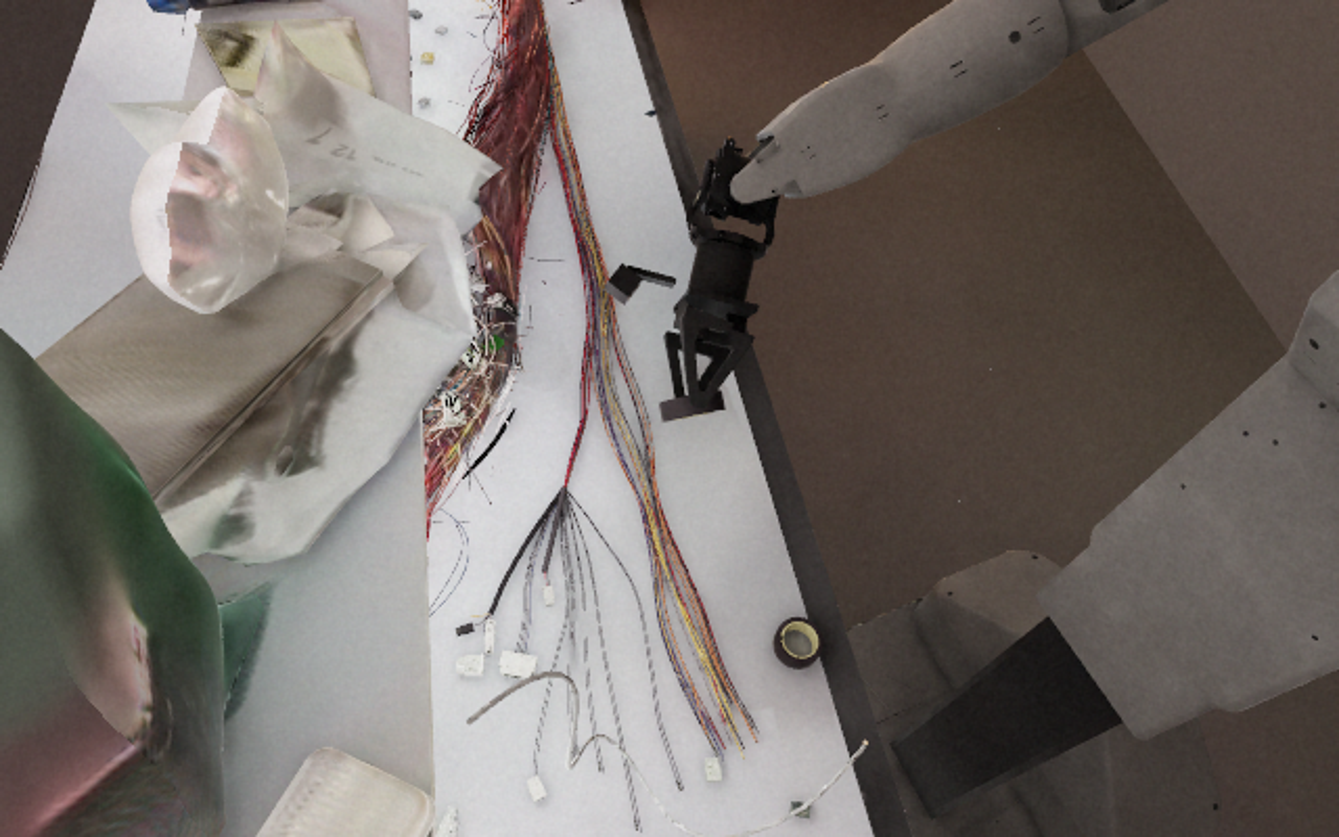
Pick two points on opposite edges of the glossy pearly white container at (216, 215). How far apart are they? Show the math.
Physical span: about 10.3 cm
Endpoints: (171, 142), (258, 282)
Span in pixels = sqrt((258 - 171)^2 + (282 - 142)^2) = 165 px
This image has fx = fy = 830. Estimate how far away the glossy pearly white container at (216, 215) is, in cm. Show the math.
Depth = focal length * physical span / span in pixels = 830 * 10.3 / 165 = 51.8 cm
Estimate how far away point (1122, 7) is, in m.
0.773
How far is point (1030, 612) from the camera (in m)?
1.289
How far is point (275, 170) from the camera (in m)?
0.583
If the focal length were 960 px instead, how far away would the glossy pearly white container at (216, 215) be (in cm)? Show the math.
Depth = focal length * physical span / span in pixels = 960 * 10.3 / 165 = 59.9 cm
